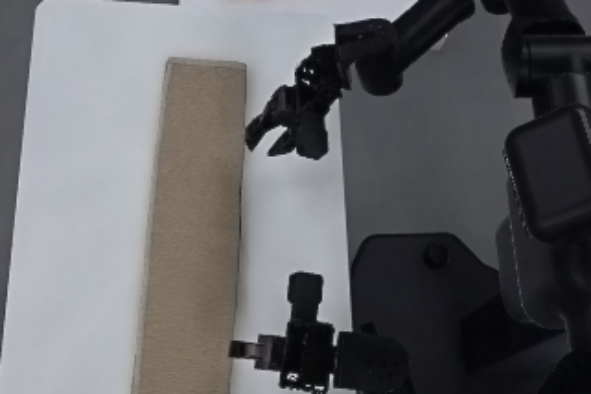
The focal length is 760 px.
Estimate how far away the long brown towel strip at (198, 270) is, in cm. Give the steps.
Physical size: about 17.1 cm
Edge pixels: (143, 266), (238, 274)
Size in pixels = sqrt((238 - 143)^2 + (274 - 266)^2) = 95 px
Depth = focal length * physical size / size in pixels = 760 * 17.1 / 95 = 136.8 cm
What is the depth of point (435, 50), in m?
2.63
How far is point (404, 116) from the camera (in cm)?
251.8
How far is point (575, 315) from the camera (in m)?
0.94
